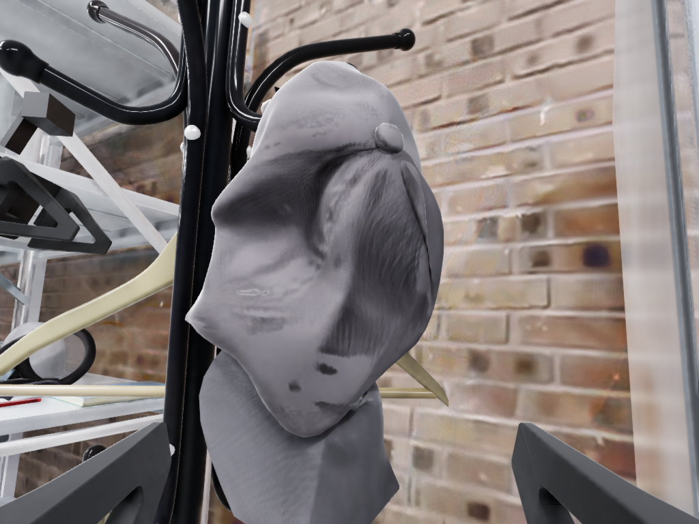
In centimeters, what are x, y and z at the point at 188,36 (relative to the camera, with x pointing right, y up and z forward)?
(-11.8, 16.4, 30.5)

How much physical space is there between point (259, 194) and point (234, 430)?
13.3 cm

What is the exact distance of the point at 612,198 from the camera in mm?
654

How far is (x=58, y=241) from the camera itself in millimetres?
422

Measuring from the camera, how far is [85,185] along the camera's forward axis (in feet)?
2.560

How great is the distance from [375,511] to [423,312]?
13.8 centimetres

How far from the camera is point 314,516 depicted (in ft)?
0.776

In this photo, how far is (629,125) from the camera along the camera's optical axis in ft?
0.990

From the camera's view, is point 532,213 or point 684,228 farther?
point 532,213

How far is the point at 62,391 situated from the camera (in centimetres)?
36.8

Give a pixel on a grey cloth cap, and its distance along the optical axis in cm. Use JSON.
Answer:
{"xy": [307, 305], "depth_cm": 20.6}

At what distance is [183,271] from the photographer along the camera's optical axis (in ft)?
1.039

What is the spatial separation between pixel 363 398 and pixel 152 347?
45.63 inches

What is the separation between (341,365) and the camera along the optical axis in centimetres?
20.6

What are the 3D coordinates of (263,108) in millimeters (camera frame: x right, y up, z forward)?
(-60, 107, 292)

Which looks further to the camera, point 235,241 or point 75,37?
point 75,37

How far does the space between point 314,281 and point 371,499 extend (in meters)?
0.148

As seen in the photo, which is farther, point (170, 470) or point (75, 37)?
point (75, 37)

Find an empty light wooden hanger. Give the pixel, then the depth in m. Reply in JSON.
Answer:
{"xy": [87, 313], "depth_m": 0.378}
